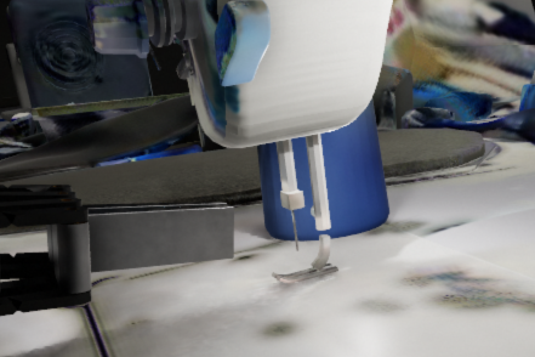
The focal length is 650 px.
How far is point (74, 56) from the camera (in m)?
1.030
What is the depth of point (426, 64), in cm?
84.8
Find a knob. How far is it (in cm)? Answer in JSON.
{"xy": [111, 21], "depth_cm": 21.6}
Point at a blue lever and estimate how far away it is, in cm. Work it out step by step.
Position in the image: (249, 21)
Edge pixels: (215, 42), (269, 42)
Size in pixels = 269 - 215 = 54 px
Physical size ≈ 1.9 cm
Distance from the camera = focal length × physical size / size in pixels = 650 × 1.9 / 54 = 22.9 cm
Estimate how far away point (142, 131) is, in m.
0.762
